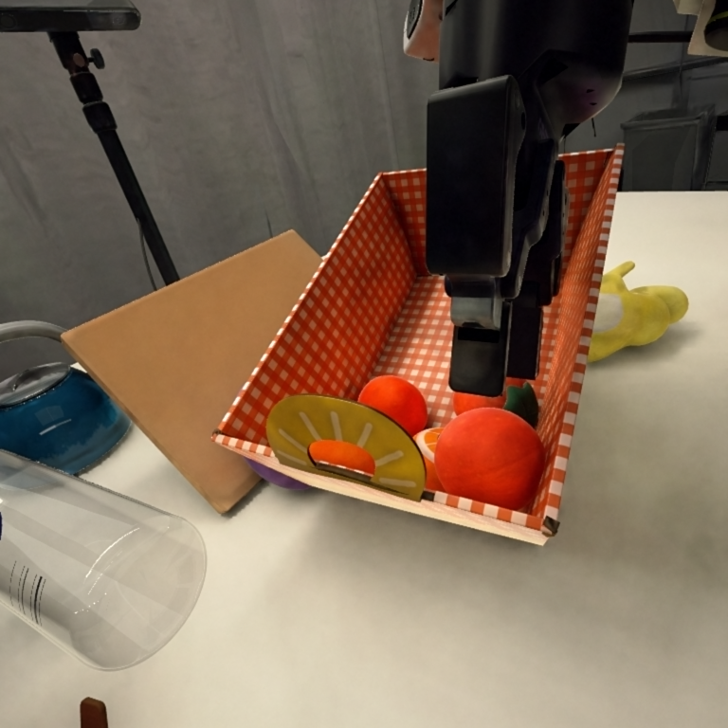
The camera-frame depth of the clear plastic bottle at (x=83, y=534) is 222 mm.
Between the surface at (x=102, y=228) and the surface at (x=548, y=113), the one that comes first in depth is the surface at (x=548, y=113).
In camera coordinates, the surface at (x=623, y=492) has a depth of 273 mm.
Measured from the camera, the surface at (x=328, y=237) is 1525 mm away.
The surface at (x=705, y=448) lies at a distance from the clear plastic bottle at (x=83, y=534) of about 371 mm.
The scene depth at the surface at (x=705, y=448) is 289 mm.
